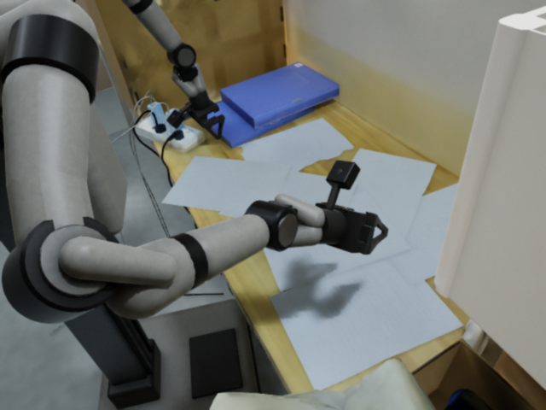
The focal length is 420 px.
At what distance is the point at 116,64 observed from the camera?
1355 millimetres

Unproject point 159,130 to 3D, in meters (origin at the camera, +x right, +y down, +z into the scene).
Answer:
(-0.350, -0.230, 1.296)

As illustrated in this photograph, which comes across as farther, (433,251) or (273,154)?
(273,154)

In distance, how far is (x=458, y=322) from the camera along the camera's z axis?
0.767 meters

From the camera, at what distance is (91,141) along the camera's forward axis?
27.84 inches

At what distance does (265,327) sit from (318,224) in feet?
0.882

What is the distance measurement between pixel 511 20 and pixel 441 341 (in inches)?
23.64

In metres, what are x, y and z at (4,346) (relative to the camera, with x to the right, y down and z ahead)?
(-1.053, 0.554, 1.654)

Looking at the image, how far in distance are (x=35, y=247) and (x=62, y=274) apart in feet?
0.103

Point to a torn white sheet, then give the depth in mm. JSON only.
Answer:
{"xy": [321, 134], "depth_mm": 1263}

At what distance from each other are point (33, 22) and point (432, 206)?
861mm

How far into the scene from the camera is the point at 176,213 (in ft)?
6.988

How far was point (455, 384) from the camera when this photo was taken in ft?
2.069

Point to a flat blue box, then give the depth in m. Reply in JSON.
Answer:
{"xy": [230, 134], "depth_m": 1.272}

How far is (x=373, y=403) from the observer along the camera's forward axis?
1.670ft

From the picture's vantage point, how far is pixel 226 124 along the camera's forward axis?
1319mm

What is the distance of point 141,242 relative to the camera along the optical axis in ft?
6.581

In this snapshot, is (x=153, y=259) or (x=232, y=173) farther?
(x=232, y=173)

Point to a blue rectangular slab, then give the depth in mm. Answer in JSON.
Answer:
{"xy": [281, 89], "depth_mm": 1368}
